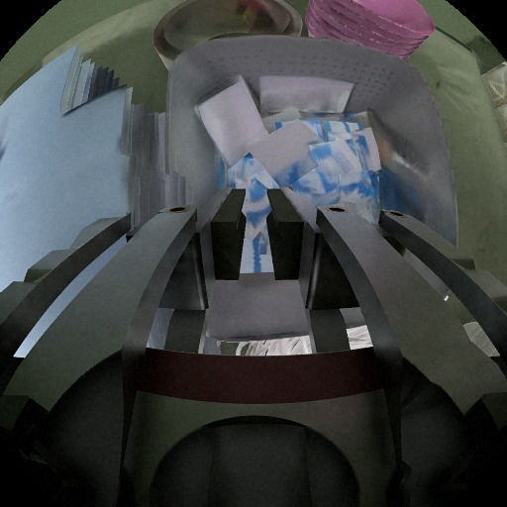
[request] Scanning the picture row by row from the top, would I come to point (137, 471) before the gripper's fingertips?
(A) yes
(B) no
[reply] B
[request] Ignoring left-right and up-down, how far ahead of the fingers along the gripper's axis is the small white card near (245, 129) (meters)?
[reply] 0.018 meters.
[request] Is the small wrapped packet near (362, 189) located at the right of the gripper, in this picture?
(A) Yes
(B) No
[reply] A
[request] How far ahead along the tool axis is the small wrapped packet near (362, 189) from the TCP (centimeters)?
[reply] 1.2 centimeters.
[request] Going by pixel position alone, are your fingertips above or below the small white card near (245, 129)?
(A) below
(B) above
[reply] A
